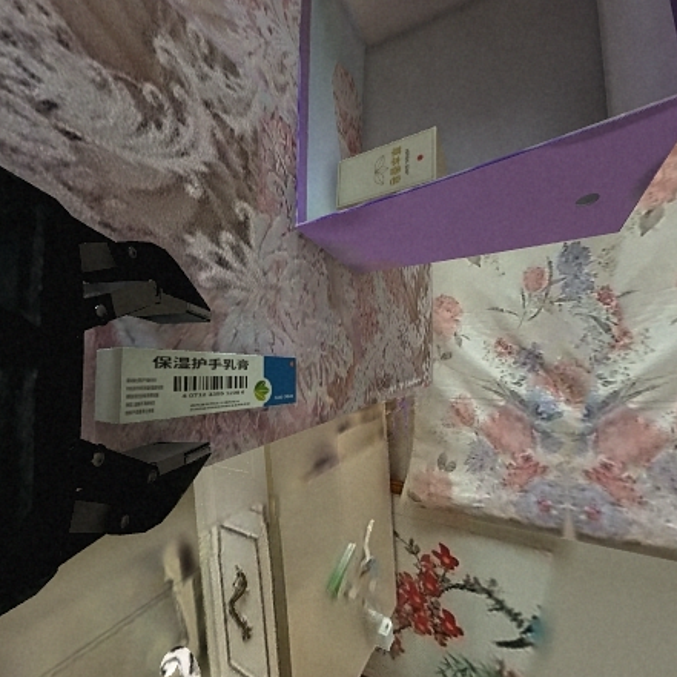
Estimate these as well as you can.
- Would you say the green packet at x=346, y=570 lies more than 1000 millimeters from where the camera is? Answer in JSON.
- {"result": false}
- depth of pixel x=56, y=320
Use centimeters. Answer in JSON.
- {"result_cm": 6.9}
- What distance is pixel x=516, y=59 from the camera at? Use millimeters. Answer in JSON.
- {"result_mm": 325}
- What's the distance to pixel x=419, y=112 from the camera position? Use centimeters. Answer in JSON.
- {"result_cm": 36.5}
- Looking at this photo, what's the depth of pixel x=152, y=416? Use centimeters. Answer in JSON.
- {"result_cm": 14.0}
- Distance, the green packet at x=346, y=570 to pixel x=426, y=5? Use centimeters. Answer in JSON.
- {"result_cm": 96.0}
